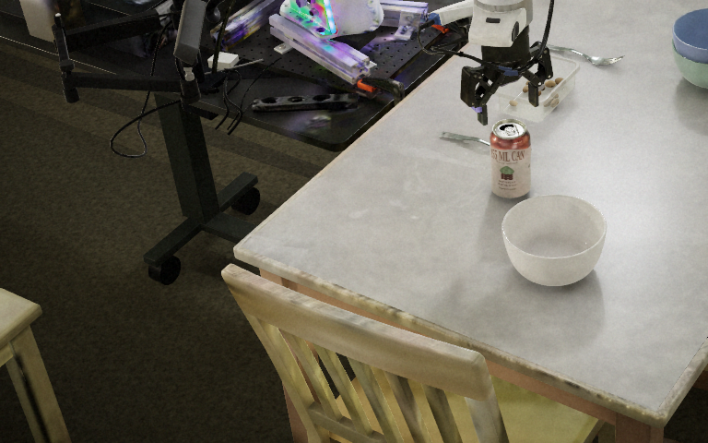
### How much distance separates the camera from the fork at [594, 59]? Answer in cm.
239

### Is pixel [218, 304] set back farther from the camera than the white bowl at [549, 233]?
yes

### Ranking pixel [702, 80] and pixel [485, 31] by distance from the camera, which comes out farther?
pixel [702, 80]

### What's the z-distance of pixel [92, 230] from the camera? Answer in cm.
341

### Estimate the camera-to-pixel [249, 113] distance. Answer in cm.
242

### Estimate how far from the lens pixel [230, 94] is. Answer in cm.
248

